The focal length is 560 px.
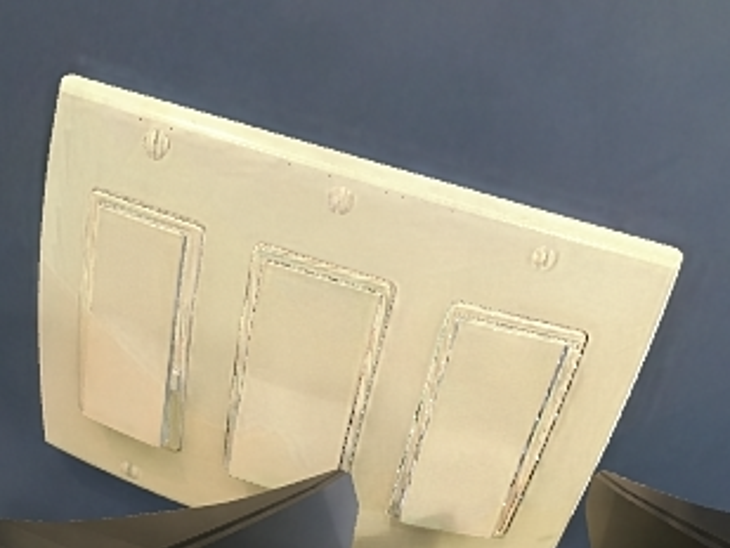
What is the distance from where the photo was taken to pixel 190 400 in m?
0.143

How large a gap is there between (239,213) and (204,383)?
0.153ft

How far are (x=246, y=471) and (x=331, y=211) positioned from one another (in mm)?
73

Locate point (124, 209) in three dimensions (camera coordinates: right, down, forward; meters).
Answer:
(-0.059, -0.014, 0.128)

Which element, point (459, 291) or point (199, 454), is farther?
point (199, 454)

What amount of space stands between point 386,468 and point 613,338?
0.066m

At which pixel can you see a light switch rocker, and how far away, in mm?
(476,402), 129 mm

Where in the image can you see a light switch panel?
[528, 263]

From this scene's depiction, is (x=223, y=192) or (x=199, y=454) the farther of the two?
(x=199, y=454)

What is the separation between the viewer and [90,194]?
5.10 inches

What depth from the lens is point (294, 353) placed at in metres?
0.132

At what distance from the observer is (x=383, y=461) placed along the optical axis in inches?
5.52

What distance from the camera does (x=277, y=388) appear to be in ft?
0.445

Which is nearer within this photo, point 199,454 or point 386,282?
point 386,282

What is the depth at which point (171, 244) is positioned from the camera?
0.420ft

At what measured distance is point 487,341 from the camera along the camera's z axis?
0.124 m

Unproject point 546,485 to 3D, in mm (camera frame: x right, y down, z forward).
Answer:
(46, 58, 137)

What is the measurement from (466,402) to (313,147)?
6.9cm

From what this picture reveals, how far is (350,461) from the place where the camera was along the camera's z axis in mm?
142
